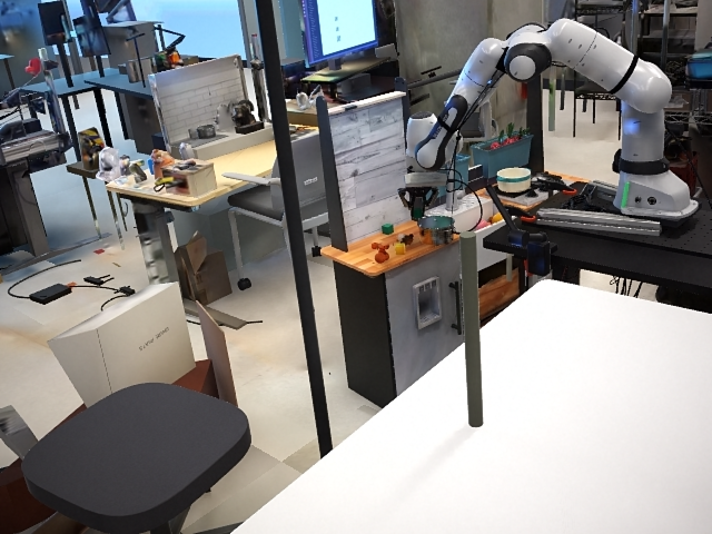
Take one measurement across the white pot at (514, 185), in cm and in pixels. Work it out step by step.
Physical span ≈ 12.6 cm
Opposite edges: (497, 180), (530, 180)
Span in the image = 530 - 497 = 33 px
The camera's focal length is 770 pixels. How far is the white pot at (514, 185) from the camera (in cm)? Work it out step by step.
Depth = focal length × physical span / span in the image = 770 × 12.6 / 33 = 294.0 cm
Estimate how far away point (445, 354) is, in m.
2.771
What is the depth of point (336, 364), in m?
3.070
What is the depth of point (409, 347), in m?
2.652
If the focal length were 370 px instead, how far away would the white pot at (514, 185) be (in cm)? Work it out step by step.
Depth = focal length × physical span / span in the image = 370 × 12.6 / 33 = 141.3 cm
